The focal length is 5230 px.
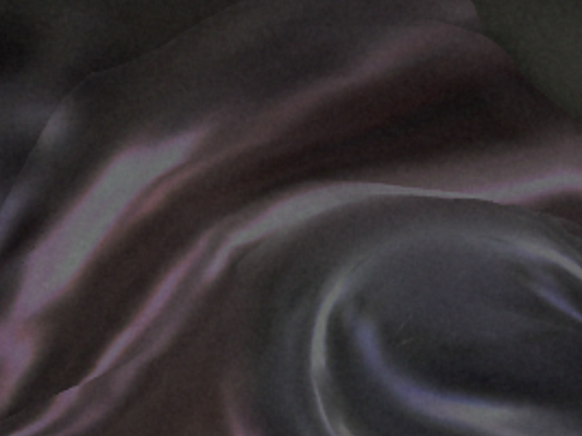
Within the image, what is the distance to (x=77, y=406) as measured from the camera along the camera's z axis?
823 mm

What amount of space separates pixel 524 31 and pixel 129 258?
10.1 centimetres

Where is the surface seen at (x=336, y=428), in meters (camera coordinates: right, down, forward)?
(0.007, 0.030, 0.757)

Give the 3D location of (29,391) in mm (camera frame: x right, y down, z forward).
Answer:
(-42, 28, 839)

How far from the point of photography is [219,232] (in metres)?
0.827

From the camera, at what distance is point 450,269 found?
759 mm

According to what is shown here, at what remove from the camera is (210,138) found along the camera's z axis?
87.0 centimetres

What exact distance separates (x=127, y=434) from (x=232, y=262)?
0.032 meters

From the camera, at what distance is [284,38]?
89.5 centimetres

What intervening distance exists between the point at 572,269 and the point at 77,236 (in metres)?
0.098

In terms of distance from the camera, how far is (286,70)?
88.7 centimetres

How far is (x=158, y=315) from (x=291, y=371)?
60mm

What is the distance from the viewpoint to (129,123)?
2.880 feet

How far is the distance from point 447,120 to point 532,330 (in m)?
0.129

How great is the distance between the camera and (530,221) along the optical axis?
2.656ft

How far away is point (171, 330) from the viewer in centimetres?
81.9

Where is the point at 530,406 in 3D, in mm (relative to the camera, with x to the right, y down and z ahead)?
(35, 27, 755)
